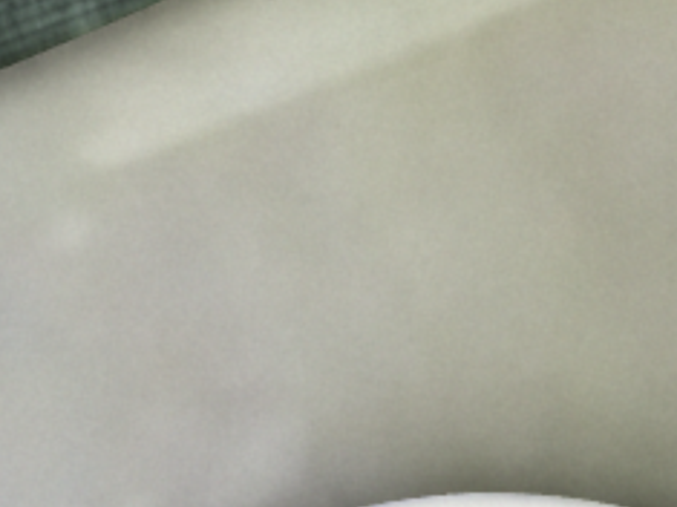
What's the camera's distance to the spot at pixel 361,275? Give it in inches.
23.5 inches

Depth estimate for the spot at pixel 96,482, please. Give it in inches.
23.2 inches

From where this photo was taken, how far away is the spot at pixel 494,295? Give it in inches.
23.4 inches

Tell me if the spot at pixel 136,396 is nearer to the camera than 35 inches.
yes

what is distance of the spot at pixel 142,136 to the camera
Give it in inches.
23.9 inches

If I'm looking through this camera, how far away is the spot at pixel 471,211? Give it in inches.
23.6 inches

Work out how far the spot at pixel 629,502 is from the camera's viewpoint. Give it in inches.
23.0 inches

